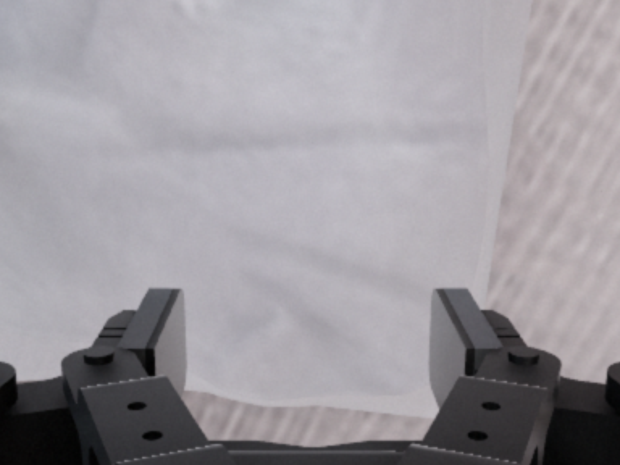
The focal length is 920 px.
Looking through the camera, the spot at x=456, y=362 is about 165 mm away.
Comparing the spot at x=527, y=457 with the spot at x=460, y=370, the nearer to the camera is the spot at x=527, y=457.
The spot at x=499, y=436 sits 112 mm from the camera.
The depth at the spot at x=0, y=439 is 139 mm.
The spot at x=8, y=412 lies at roughly 140 mm from the camera.
In this image, the depth of the spot at x=29, y=397 is roughly 145 mm.
